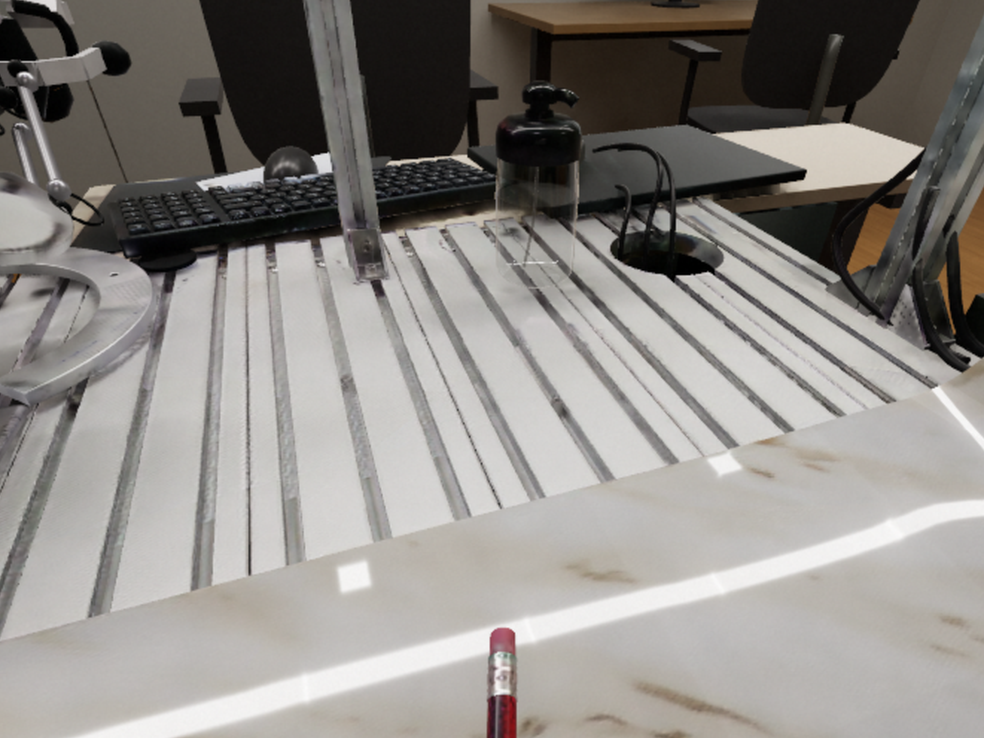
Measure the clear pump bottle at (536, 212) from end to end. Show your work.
Actual span ≈ 9.0 cm
Edges: (535, 288), (537, 166)
Apparent span = √((537 - 535)² + (288 - 166)²) = 122 px
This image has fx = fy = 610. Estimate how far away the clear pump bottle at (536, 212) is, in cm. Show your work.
Depth = focal length · actual span / apparent span = 610 · 9.0 / 122 = 45.0 cm
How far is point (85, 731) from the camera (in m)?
0.219
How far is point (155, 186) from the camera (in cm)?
71.6
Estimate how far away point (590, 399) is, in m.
0.380
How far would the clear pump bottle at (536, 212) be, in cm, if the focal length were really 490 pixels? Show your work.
Depth = focal length · actual span / apparent span = 490 · 9.0 / 122 = 36.1 cm
